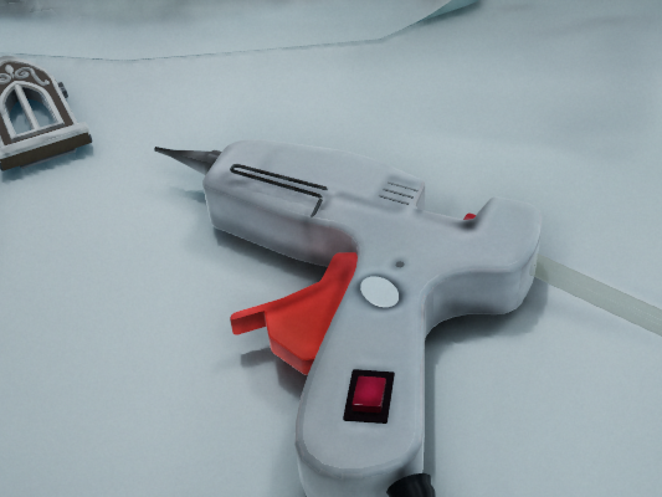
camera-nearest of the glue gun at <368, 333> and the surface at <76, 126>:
The glue gun at <368, 333>.
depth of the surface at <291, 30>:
39.6 cm.
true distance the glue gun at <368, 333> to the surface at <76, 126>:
16.5 cm.
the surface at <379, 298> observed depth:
23.7 cm.
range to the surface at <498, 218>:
26.0 cm.
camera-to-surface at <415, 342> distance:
22.5 cm.
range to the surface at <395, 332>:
22.8 cm.
